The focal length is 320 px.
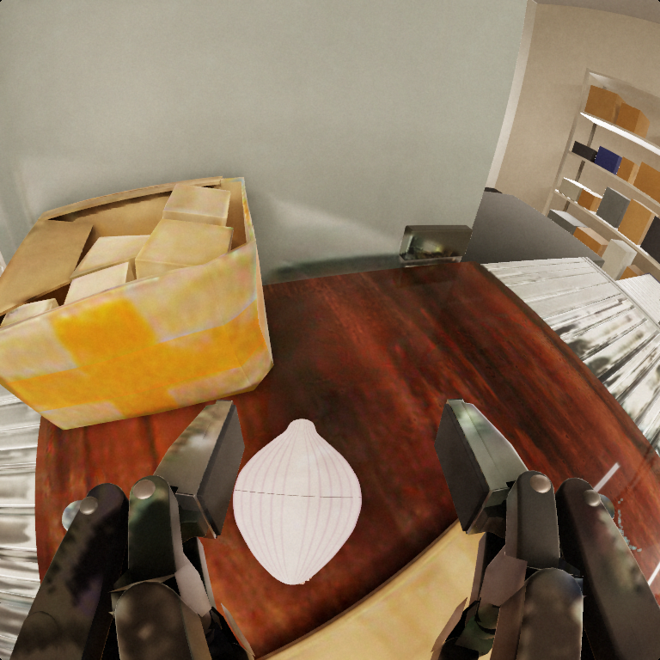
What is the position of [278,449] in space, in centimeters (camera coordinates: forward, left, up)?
(18.9, 3.2, -7.5)

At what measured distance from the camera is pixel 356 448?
0.778 ft

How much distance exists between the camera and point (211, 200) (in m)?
0.23

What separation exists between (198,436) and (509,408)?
292 millimetres

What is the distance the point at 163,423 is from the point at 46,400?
0.10 m

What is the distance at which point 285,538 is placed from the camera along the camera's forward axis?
0.15m

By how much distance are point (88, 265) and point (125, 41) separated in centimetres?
20.7

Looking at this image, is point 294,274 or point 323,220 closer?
point 323,220

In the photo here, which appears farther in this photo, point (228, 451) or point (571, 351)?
point (571, 351)

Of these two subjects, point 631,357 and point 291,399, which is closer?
point 291,399

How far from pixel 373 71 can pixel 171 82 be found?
203 millimetres

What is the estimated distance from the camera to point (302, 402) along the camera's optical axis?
0.865ft

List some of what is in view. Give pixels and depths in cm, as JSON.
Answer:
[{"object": "halved purple onion", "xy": [285, 464], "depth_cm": 18.2}]

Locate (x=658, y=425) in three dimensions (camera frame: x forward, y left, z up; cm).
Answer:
(25.4, -44.3, -12.9)

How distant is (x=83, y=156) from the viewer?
0.21m

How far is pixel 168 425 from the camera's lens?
0.23 m

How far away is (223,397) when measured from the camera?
0.844 feet

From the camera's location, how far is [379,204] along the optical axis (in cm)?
38.5
